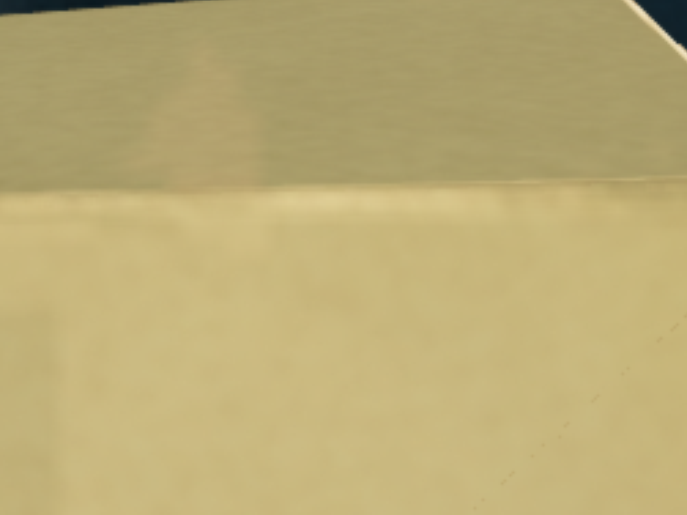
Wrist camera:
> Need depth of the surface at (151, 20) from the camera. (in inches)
Approximately 6.5 in
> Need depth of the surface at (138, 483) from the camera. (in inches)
Approximately 4.5 in
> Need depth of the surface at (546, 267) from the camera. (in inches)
Approximately 4.4 in
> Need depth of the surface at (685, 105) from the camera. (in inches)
Approximately 5.1 in
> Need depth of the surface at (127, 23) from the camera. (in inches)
Approximately 6.4 in
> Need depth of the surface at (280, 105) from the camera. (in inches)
Approximately 5.1 in
